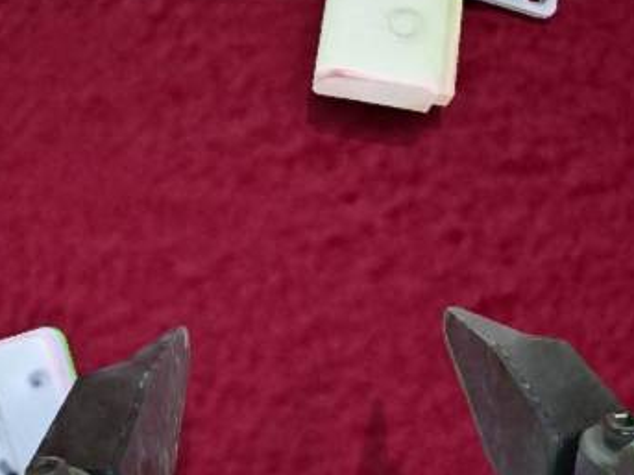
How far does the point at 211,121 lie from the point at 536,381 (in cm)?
13.4

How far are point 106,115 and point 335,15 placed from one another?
0.075 metres

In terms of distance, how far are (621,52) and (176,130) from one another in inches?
5.83

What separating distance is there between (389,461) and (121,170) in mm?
116

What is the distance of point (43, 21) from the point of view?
0.196 meters

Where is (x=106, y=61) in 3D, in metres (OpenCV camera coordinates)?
(-0.065, -0.055, 0.195)

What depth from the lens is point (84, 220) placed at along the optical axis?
0.189 meters

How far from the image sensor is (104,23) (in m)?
0.197

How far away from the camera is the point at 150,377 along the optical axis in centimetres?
9.7

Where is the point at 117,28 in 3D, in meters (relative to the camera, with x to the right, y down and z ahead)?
(-0.062, -0.066, 0.197)

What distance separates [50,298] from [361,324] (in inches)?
3.60

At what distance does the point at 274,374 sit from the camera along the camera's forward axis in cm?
18.7

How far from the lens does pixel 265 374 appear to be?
0.613 ft

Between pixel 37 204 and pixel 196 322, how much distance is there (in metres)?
0.061

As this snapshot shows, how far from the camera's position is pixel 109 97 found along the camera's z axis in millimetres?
194

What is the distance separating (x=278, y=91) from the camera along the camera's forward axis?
0.197 meters

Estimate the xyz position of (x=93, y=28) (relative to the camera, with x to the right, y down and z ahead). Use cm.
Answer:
(-7.0, -6.7, 19.7)

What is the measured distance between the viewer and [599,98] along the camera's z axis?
20.2cm
